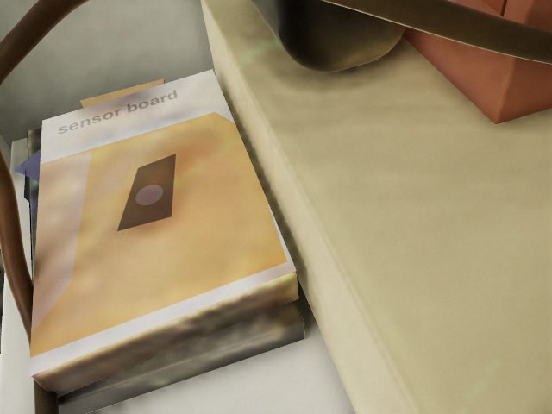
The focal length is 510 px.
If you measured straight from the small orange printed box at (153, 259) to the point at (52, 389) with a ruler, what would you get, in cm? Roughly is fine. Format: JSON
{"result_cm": 5}

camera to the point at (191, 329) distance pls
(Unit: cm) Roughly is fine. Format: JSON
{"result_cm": 16}

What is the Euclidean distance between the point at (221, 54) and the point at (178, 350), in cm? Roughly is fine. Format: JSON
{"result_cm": 13}

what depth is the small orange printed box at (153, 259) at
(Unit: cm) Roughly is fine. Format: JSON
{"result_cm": 17}

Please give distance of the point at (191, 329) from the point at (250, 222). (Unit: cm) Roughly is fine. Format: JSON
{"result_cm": 4}

